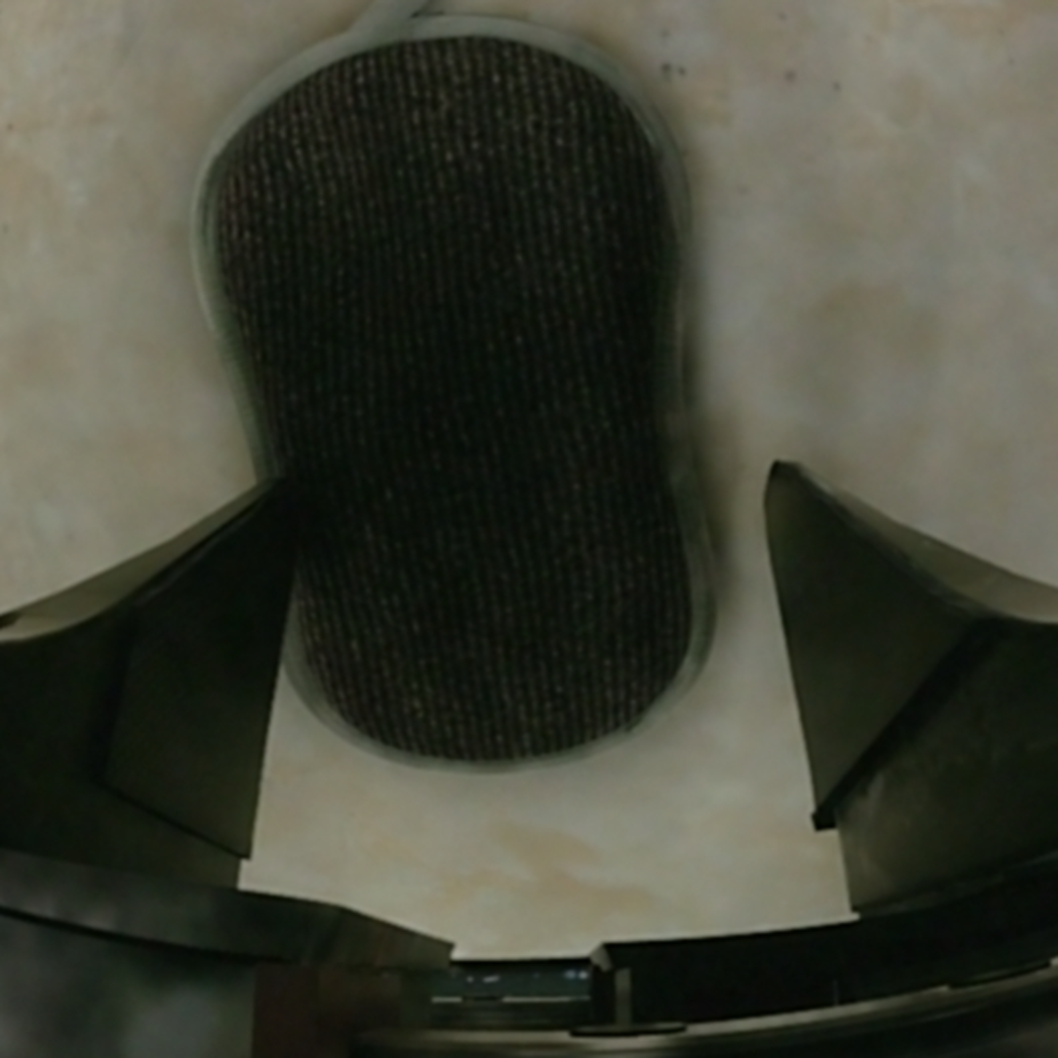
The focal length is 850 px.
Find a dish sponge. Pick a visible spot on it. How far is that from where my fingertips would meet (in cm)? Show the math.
Where the fingertips would meet: pixel (526, 465), depth ≈ 14.6 cm
Dish sponge: pixel (417, 413), depth ≈ 14.8 cm
Forward = object depth − fingertip depth = 14.8 − 14.6 = 0.2 cm
Right of the fingertips ≈ -1.9 cm
Down from the fingertips ≈ -0.9 cm
Straight-line distance = √(forward² + right² + down²) = √(0.2² + (-1.9)² + (-0.9)²) = 2.1 cm
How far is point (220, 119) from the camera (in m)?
0.153
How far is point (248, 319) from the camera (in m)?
0.146
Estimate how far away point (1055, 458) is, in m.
0.172
